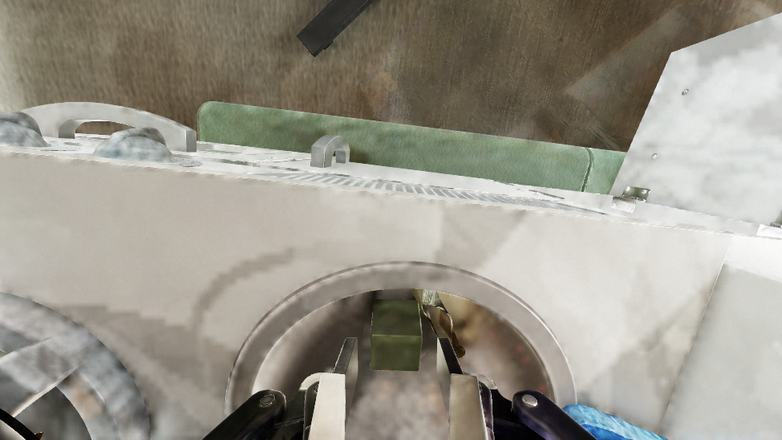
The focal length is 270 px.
TCP approach distance the surface at [453, 146] ... 36.3cm.
in-hand camera vertical offset from the gripper axis to the brown wavy strip ... 2.9cm up.
the brown wavy strip offset from fingertips along pointing direction ... 0.9cm.
lateral correction for the brown wavy strip ... Right.
the surface at [453, 146] left-right offset relative to the gripper ... 10.8cm to the right.
fingertips to the surface at [428, 323] ... 4.3cm.
fingertip offset to the surface at [403, 368] ... 0.4cm to the right, 1.5cm down, 0.9cm forward.
